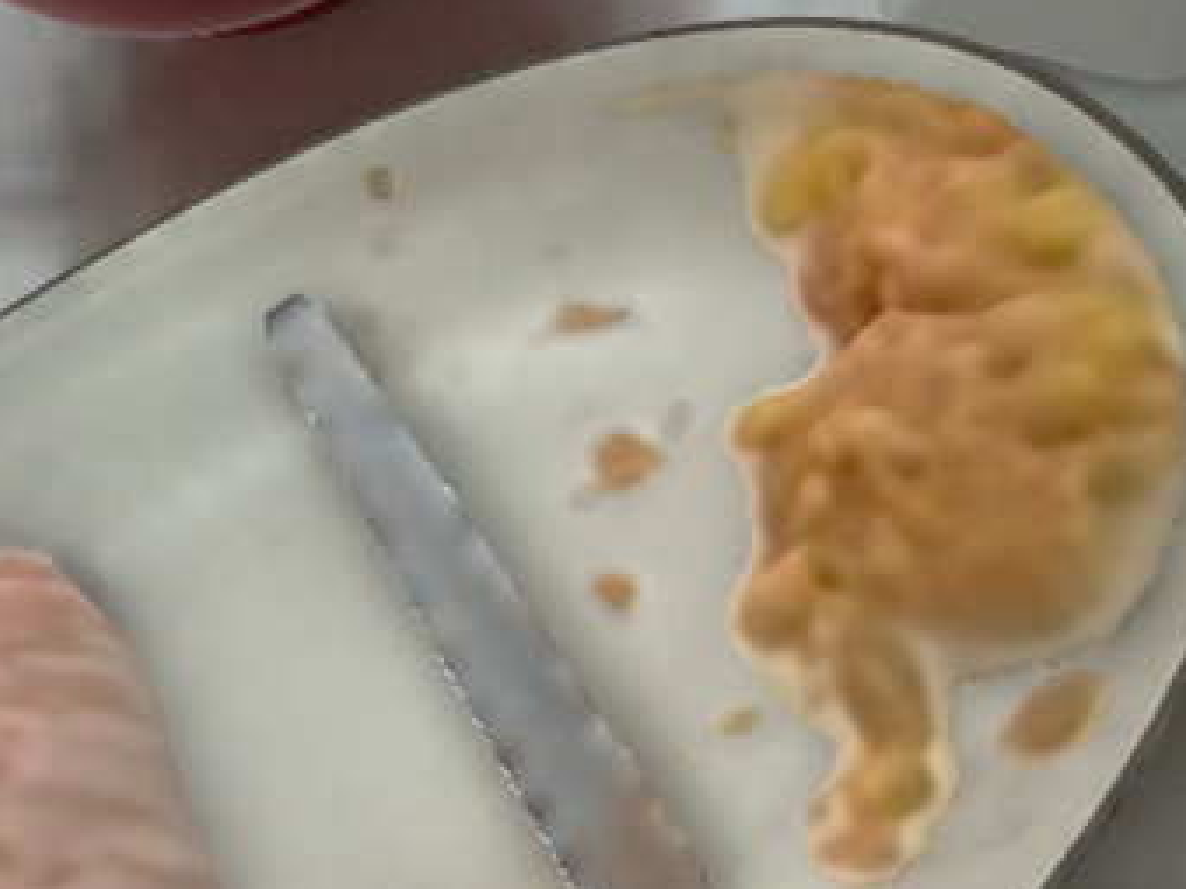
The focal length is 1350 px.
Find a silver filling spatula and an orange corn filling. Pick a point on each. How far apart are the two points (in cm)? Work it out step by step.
Silver filling spatula: at (477, 642), depth: about 20.7 cm
Orange corn filling: at (988, 344), depth: about 19.9 cm
Difference in the image plane: about 8.8 cm
Depth difference = 20.7 - 19.9 = 0.8 cm
Total distance = sqrt(difference in the image plane^2 + depth difference^2) = sqrt(8.8^2 + 0.8^2) = 8.8 cm
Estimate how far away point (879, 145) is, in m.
0.219
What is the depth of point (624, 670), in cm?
20.7
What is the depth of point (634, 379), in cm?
23.2
